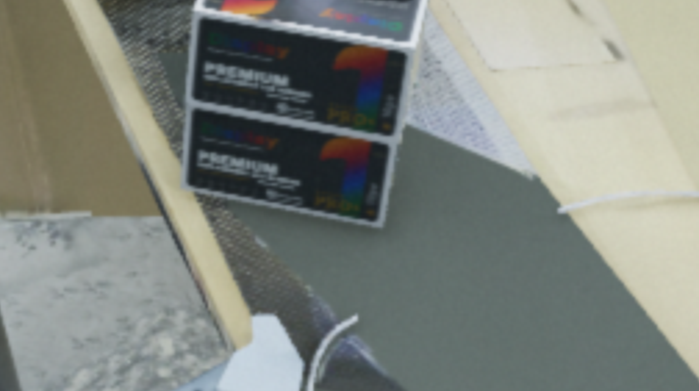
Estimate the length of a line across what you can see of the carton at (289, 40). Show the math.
Actual span ≈ 19.4 cm
Endpoints: (191, 24), (418, 62)
Span in the image = √((418 - 191)² + (62 - 24)²) = 230 px
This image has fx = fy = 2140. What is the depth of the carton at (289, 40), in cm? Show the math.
Depth = focal length · actual span / span in the image = 2140 · 19.4 / 230 = 180.5 cm
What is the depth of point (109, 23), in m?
2.122
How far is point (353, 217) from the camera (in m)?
1.925
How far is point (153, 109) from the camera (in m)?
2.031
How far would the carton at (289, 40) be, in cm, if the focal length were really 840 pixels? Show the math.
Depth = focal length · actual span / span in the image = 840 · 19.4 / 230 = 70.9 cm
